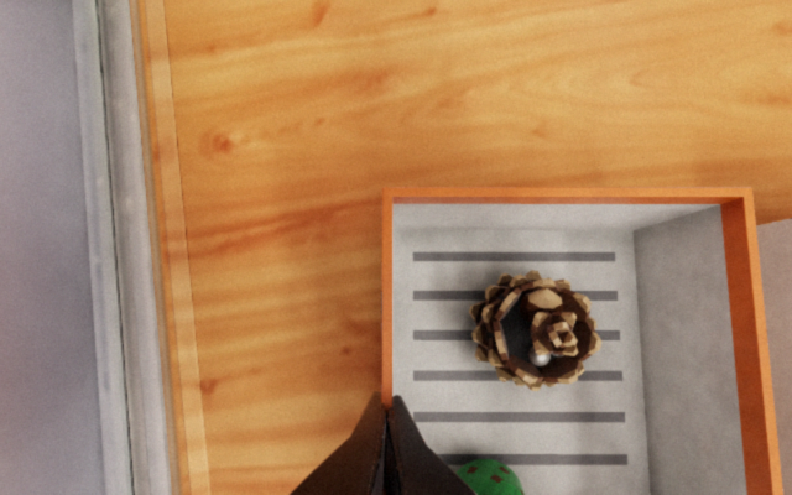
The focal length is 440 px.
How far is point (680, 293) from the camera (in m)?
0.154
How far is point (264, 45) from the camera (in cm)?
23.9
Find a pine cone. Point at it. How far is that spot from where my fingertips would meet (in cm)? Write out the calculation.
Where the fingertips would meet: at (387, 396), depth ≈ 12.5 cm
Pine cone: at (499, 331), depth ≈ 14.2 cm
Forward = object depth − fingertip depth = 14.2 − 12.5 = 1.7 cm
Right of the fingertips ≈ 3.6 cm
Down from the fingertips ≈ -1.5 cm
Total distance = √(forward² + right² + down²) = √(1.7² + 3.6² + (-1.5)²) = 4.3 cm
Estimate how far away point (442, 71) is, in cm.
23.7
